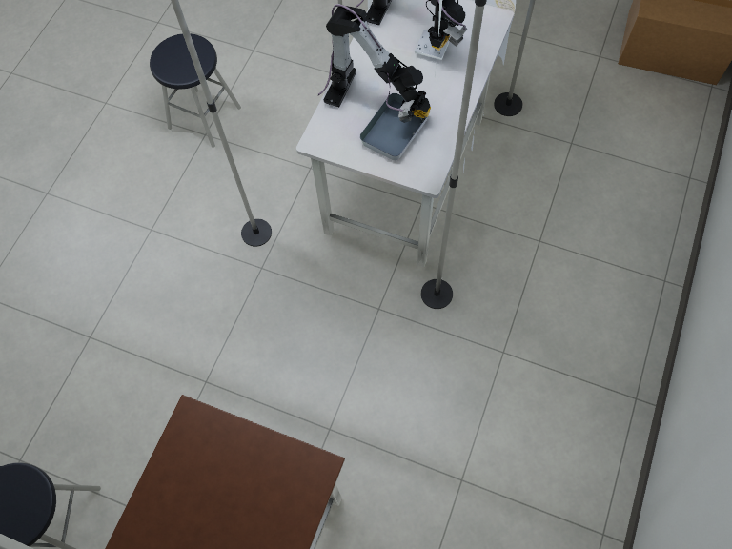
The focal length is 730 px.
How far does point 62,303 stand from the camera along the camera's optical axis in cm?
346.8

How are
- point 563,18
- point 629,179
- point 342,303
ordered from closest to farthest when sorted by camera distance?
point 342,303, point 629,179, point 563,18

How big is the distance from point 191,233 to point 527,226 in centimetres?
164.5

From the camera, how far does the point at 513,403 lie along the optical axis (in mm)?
3205

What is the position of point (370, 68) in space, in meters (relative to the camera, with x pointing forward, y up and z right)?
(3.057, 0.860, 0.018)

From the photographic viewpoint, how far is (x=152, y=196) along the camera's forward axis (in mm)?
3698

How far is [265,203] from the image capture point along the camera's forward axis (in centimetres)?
366.2

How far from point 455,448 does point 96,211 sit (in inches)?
82.61

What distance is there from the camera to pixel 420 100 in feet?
9.310

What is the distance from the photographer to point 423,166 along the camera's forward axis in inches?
112.19

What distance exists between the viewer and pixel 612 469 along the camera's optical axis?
3077mm

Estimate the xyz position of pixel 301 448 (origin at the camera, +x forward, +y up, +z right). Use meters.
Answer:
(2.410, -0.571, -0.211)

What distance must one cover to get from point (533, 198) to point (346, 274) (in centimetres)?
100.3

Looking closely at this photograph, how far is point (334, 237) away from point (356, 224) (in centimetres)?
22.2

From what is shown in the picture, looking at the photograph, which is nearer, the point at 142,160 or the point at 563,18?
the point at 142,160

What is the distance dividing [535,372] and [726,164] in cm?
134.2

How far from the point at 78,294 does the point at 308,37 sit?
1.867 metres

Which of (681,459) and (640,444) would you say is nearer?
(681,459)

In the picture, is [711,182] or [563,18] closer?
[711,182]

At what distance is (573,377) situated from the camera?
3.245 m

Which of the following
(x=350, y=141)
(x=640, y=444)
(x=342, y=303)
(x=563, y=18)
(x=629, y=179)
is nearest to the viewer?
(x=350, y=141)

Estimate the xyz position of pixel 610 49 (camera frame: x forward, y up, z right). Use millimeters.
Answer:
(4004, 1230, 1334)

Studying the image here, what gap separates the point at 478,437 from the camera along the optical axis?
10.327 ft
